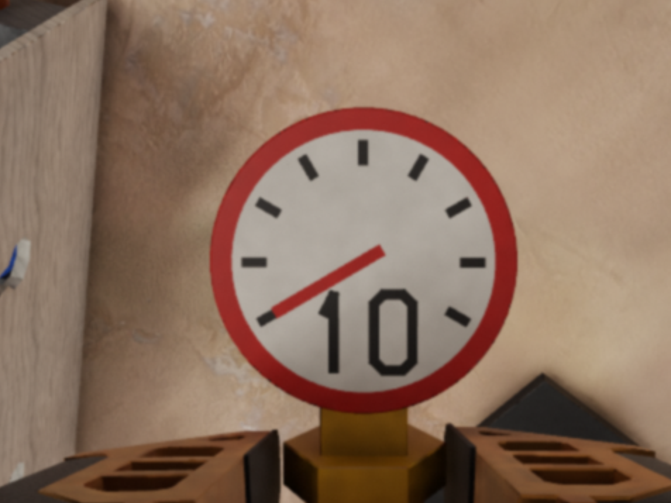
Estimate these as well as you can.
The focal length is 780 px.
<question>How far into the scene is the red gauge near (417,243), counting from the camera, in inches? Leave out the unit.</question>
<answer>4.8</answer>
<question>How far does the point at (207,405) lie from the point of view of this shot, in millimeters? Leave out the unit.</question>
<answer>428</answer>
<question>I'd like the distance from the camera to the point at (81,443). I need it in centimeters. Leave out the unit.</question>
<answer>44.8</answer>
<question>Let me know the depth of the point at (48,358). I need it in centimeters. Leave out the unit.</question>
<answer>35.7</answer>
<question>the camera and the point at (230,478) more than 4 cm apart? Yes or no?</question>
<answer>yes</answer>
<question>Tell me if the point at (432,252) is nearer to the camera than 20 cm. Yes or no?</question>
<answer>yes</answer>
